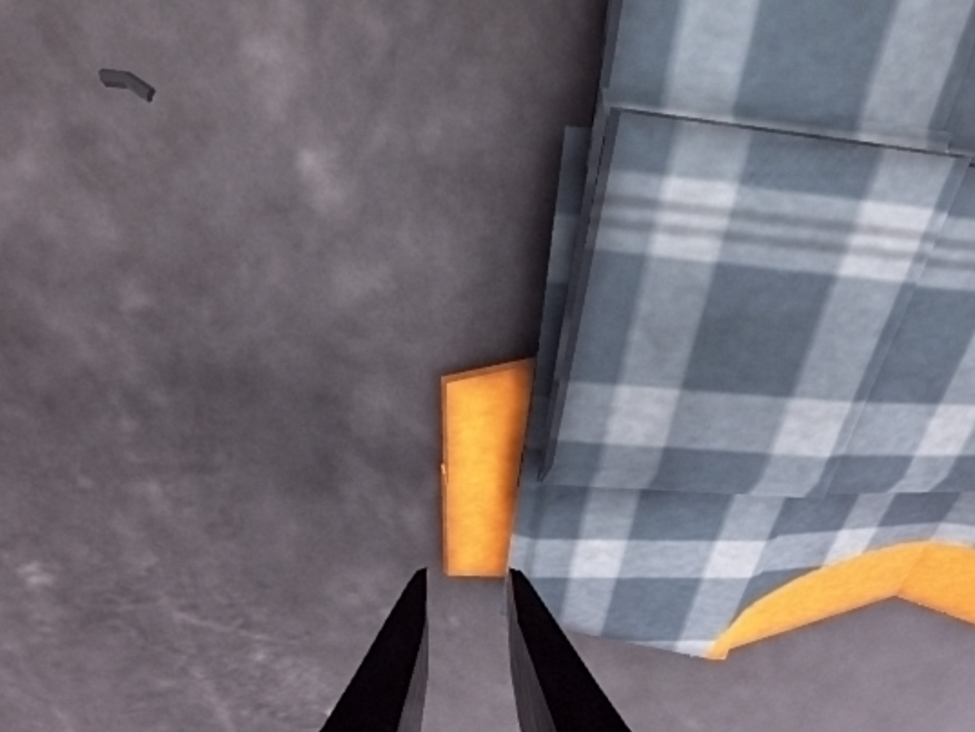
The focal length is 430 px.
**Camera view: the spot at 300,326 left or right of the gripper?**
Left

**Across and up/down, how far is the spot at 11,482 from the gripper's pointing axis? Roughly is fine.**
Left: 12 cm and up: 2 cm

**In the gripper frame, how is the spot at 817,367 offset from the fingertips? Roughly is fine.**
Right: 7 cm, up: 5 cm and forward: 1 cm

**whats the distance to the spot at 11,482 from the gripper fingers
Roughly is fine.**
12 cm

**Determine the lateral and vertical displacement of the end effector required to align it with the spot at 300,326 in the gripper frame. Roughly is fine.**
Left: 4 cm and up: 6 cm

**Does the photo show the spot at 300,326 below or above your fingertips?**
Above

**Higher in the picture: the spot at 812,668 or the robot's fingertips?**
The robot's fingertips

